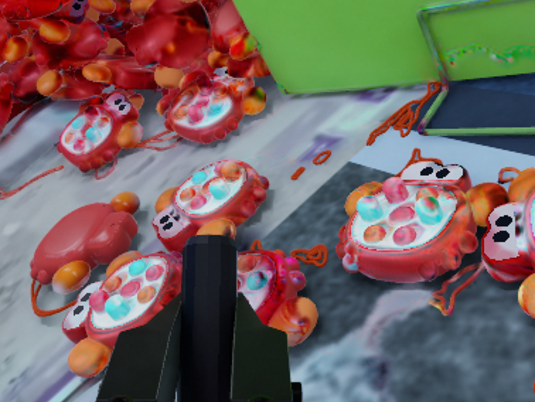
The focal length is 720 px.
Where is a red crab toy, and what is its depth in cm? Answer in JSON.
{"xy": [118, 125], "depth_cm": 79.1}
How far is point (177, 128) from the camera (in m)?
0.721
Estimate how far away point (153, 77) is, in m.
0.829
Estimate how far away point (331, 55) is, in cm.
66.2
